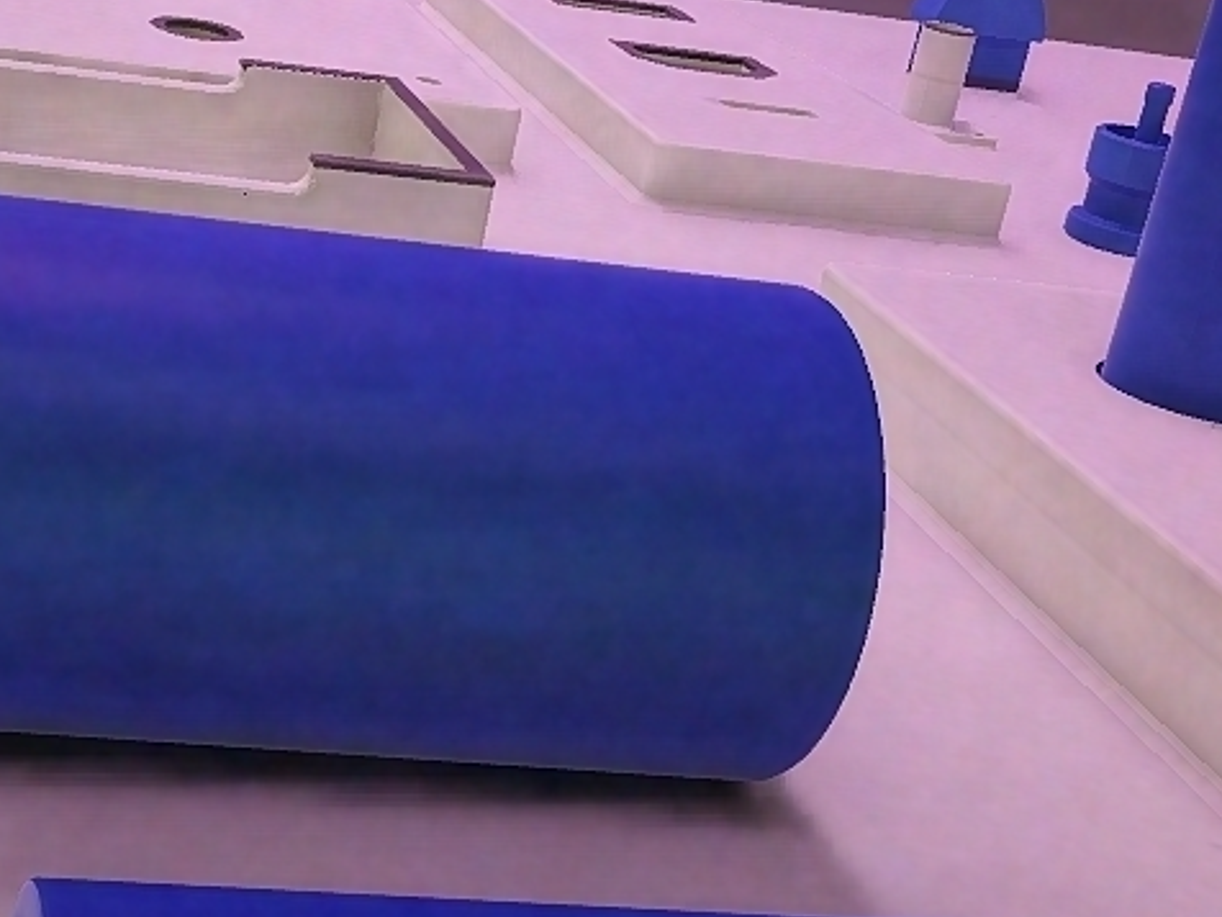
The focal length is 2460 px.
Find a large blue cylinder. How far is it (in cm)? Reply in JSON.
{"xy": [627, 545], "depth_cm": 14.6}
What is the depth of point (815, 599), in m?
0.149
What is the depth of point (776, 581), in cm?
14.9
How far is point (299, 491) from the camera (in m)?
0.142
